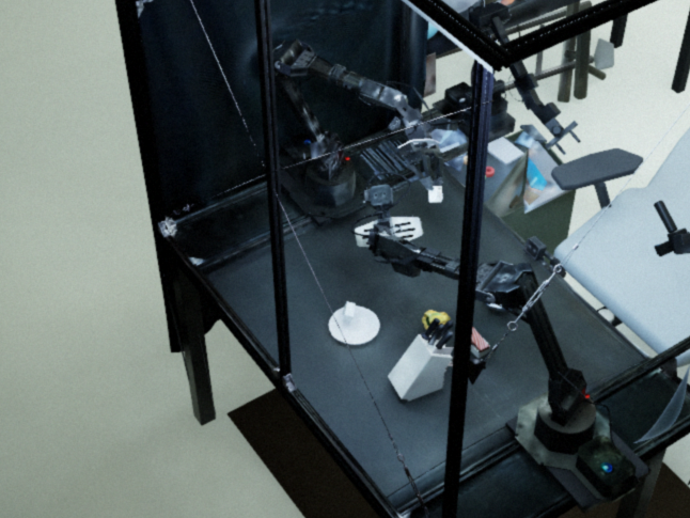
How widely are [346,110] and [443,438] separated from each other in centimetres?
105.2

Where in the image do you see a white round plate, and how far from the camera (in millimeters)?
(366, 323), 2898 millimeters

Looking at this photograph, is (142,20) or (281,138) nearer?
(142,20)

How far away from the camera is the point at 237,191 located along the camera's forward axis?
3.270m

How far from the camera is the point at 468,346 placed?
6.368 feet

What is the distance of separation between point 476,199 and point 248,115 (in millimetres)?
1454

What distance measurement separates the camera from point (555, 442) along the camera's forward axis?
2575 mm

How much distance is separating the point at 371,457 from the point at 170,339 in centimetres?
100.6

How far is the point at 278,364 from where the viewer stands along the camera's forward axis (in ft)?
9.230

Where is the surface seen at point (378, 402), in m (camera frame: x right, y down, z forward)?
(0.076, 0.325, 2.735)

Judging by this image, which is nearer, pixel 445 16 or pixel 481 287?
pixel 445 16

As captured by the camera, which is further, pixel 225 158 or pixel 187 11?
pixel 225 158

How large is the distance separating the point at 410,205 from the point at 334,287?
357mm

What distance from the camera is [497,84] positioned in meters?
3.315

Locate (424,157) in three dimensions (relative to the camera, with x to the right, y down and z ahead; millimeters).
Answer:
(184, -235, 2785)

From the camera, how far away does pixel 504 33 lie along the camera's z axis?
3.127 m

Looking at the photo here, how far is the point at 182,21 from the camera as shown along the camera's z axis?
108.11 inches

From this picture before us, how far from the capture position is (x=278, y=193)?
7.665 ft
